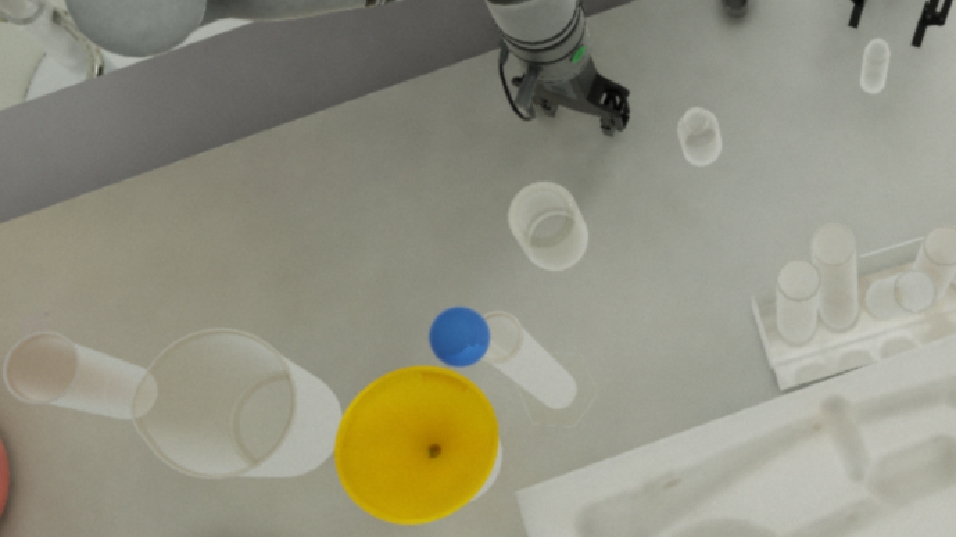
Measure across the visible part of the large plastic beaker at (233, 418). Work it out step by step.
Real size ≈ 10.2 cm
Edges: (193, 477), (279, 353)
Size in pixels = √((279 - 193)² + (477 - 353)²) = 151 px
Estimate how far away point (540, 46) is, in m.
0.938
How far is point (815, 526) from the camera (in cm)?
94.8
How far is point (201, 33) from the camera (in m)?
2.033
